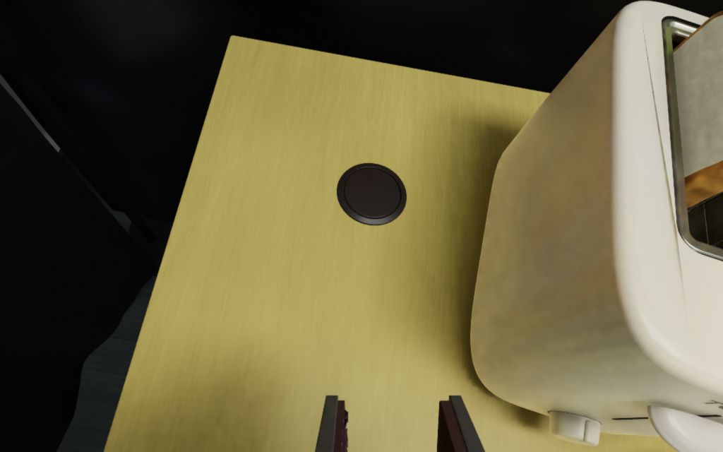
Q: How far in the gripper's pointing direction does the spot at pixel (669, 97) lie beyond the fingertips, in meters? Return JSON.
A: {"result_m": 0.109}
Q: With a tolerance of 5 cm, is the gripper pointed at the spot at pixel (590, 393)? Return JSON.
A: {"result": false}
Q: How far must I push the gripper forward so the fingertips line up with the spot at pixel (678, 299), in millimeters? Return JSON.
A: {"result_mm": 42}
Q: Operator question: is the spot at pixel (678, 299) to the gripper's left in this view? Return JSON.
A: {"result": false}
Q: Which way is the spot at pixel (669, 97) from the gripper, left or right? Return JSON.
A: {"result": "right"}
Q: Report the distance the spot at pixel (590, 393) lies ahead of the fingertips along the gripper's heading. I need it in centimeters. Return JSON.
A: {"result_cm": 6.9}
